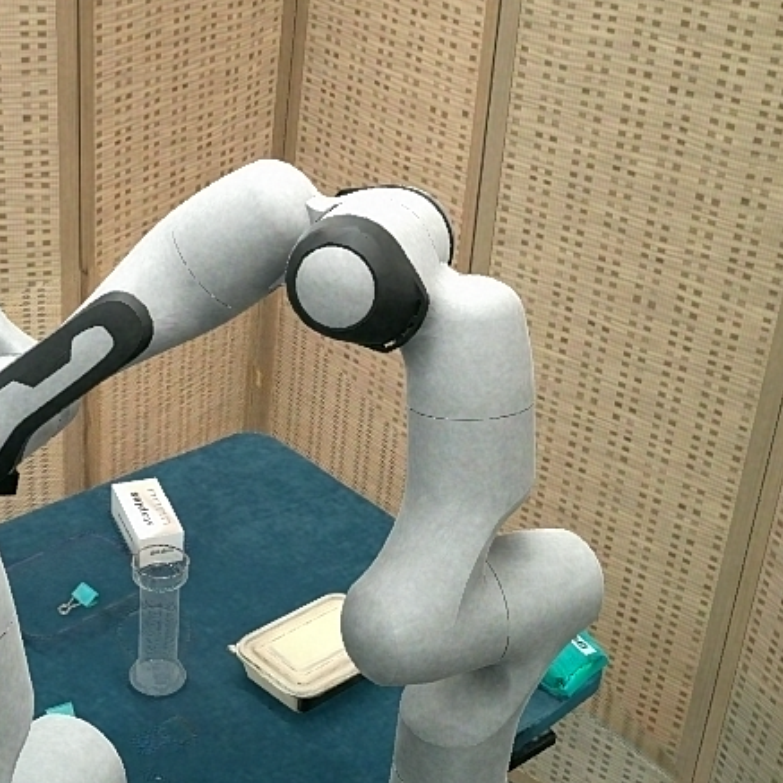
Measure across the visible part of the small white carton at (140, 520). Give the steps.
Physical size ≈ 7.3 cm
Edge pixels: (121, 530), (170, 505)
Size in the image = √((170 − 121)² + (530 − 505)²) = 55 px
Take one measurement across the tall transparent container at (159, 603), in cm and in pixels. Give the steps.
Physical size ≈ 17.6 cm
Edge pixels: (158, 694), (160, 544)
Size in the image = √((160 − 158)² + (694 − 544)²) = 150 px
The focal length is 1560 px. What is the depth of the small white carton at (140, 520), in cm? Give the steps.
Depth = focal length × physical size ÷ size in the image = 1560 × 7.3 ÷ 55 = 207.1 cm
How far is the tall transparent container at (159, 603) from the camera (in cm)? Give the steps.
Depth = focal length × physical size ÷ size in the image = 1560 × 17.6 ÷ 150 = 183.0 cm
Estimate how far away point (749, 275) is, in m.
2.054
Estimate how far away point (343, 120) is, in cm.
246.8
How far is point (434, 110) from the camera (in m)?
2.298
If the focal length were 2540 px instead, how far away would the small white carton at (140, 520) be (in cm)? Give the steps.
Depth = focal length × physical size ÷ size in the image = 2540 × 7.3 ÷ 55 = 337.1 cm
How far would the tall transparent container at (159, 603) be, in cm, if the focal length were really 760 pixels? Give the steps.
Depth = focal length × physical size ÷ size in the image = 760 × 17.6 ÷ 150 = 89.2 cm
